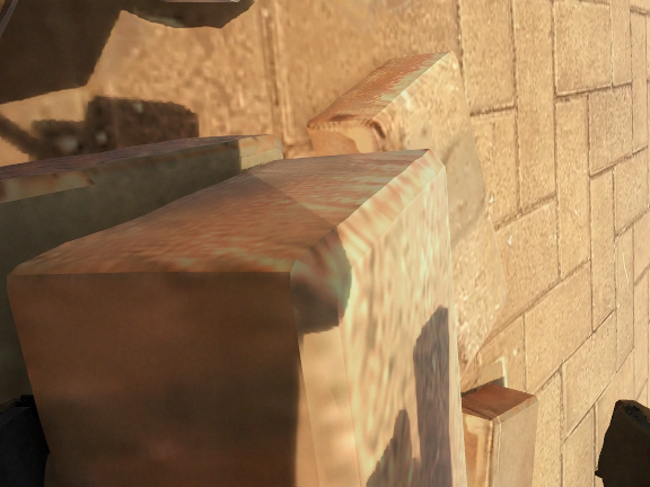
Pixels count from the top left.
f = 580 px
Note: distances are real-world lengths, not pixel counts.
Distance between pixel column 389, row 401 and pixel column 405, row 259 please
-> 2.6 centimetres
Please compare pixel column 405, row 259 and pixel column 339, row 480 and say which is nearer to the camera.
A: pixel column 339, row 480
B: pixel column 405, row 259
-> A
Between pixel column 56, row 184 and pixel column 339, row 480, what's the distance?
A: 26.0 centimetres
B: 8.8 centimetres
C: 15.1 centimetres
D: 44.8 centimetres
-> B
